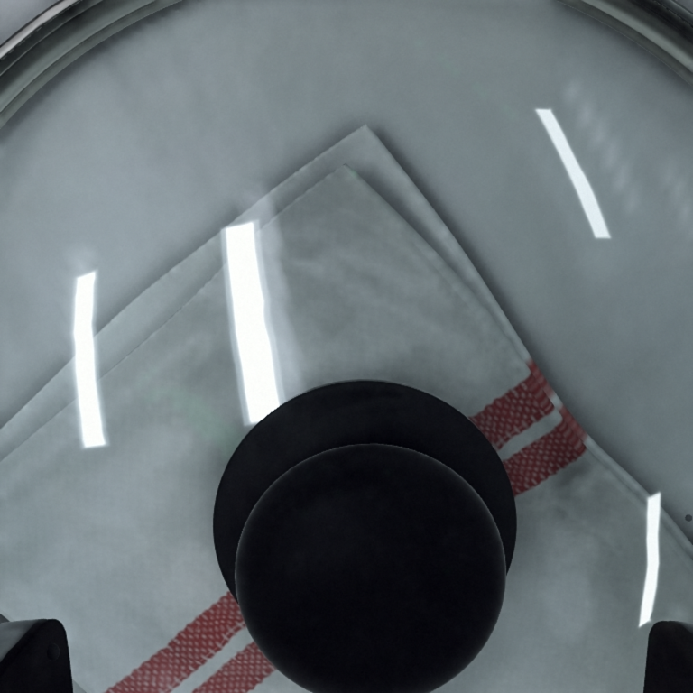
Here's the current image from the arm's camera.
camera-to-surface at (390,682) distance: 10.2 cm
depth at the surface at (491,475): 12.1 cm
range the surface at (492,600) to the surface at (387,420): 3.5 cm
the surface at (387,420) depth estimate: 11.8 cm
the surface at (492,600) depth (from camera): 10.2 cm
